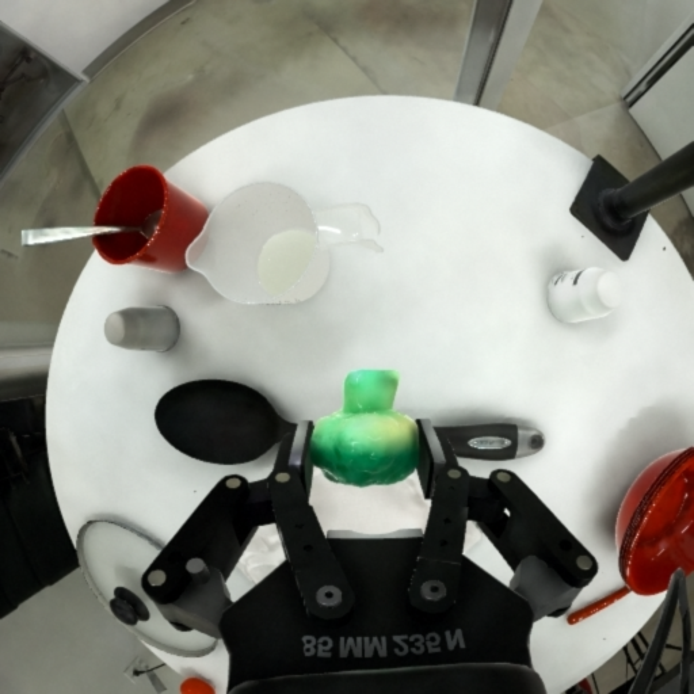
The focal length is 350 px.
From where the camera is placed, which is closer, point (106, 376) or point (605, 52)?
point (106, 376)

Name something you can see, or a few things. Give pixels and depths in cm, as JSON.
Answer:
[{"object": "grey shaker", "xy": [130, 327], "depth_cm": 24.6}, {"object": "clear measuring cup", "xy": [254, 267], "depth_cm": 29.3}, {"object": "green broccoli", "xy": [336, 441], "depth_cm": 14.0}, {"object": "utensil", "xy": [50, 237], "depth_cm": 20.0}, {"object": "red bowl", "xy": [628, 517], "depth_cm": 21.7}, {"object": "black serving spoon", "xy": [254, 429], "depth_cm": 29.7}]

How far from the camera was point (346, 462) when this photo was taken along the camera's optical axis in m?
0.14

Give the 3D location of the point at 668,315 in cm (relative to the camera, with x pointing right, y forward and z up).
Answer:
(32.9, 24.6, 3.3)

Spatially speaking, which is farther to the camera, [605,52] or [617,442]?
[605,52]

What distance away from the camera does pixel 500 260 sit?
0.884 feet

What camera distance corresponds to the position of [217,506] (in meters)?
0.10

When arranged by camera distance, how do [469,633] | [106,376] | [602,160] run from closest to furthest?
[469,633], [602,160], [106,376]

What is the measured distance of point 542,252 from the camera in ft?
0.87

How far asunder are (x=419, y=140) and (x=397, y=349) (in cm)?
19.1

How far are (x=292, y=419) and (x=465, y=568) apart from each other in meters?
0.23

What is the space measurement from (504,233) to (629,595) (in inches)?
18.63

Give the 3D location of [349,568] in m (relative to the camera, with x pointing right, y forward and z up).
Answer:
(0.001, 0.084, -0.062)

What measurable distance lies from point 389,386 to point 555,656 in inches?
19.01

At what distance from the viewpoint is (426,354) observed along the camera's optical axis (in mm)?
281

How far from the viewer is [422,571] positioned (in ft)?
0.25

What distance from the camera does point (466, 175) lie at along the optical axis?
0.27 m

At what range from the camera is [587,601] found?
265 millimetres
